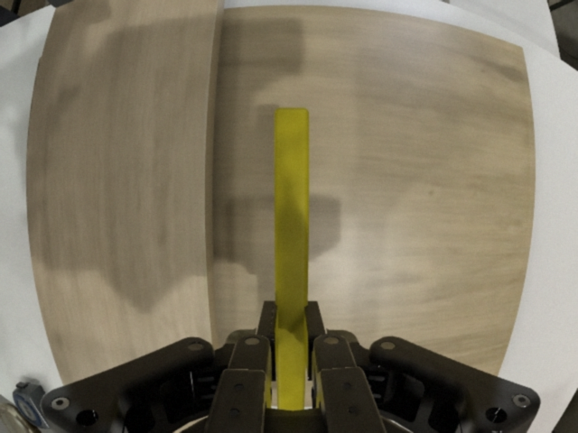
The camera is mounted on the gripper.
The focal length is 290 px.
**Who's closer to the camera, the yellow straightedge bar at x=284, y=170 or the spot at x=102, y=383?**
The spot at x=102, y=383

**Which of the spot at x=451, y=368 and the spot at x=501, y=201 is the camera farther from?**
The spot at x=501, y=201

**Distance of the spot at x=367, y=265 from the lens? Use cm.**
19.2 cm

